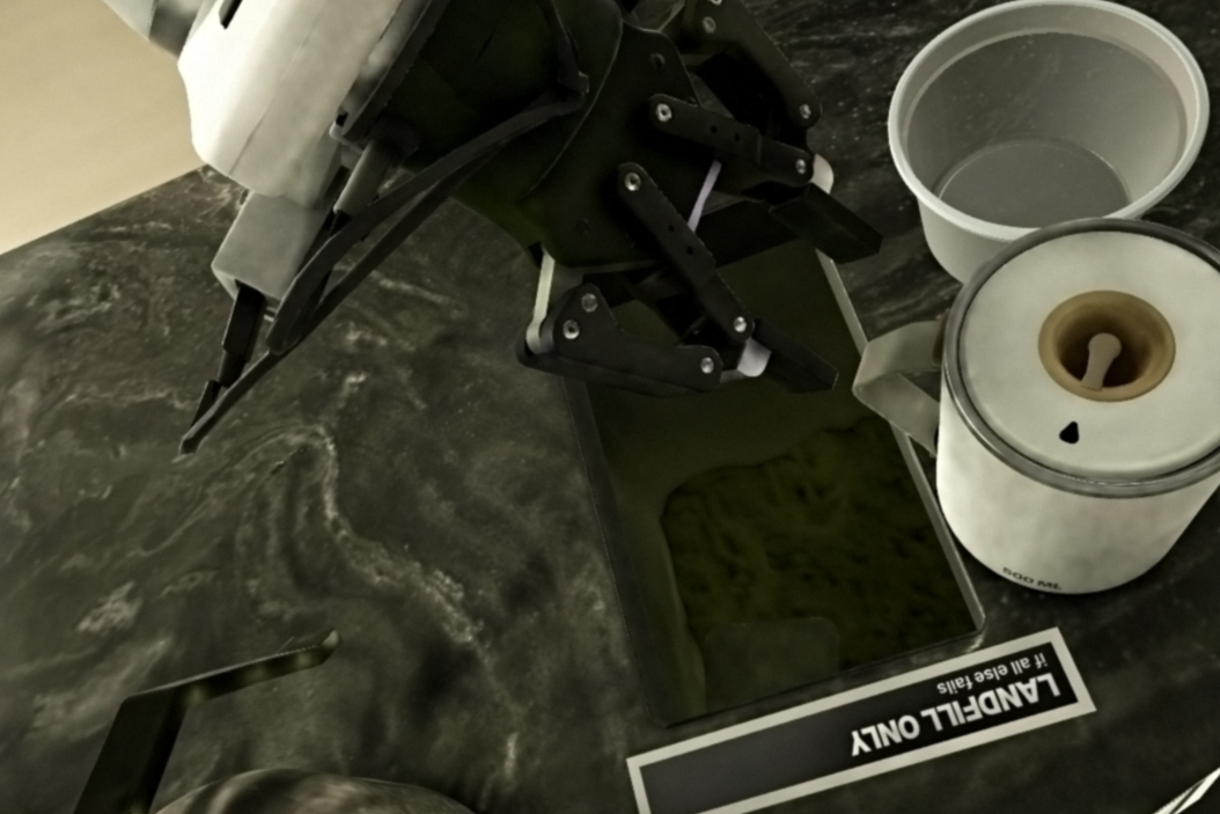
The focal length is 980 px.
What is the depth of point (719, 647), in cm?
84.9
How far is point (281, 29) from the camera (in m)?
0.195
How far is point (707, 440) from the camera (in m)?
1.039
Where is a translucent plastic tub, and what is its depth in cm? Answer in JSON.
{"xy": [1075, 103], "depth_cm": 44.6}
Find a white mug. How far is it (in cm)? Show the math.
Position in the image: (982, 483)
Edges: (993, 253), (1188, 524)
Size in the image = √((1188 - 993)² + (524 - 253)²) = 334 px
Real size ≈ 10.5 cm
Depth = focal length × real size / size in the image = 980 × 10.5 / 334 = 30.8 cm
